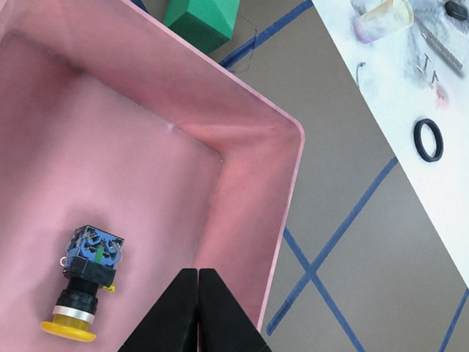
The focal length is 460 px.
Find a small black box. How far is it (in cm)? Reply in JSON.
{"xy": [454, 8], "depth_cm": 96.8}
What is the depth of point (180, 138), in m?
0.43
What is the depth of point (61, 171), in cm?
36.1
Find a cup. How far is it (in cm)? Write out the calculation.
Position in the image: (372, 23)
Endpoints: (377, 6), (388, 34)
Apparent size = sqrt((388 - 377)^2 + (34 - 6)^2) = 30 px
Actual size ≈ 4.9 cm
Distance = focal length * actual size / apparent size = 460 * 4.9 / 30 = 75.1 cm
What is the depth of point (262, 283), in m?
0.34
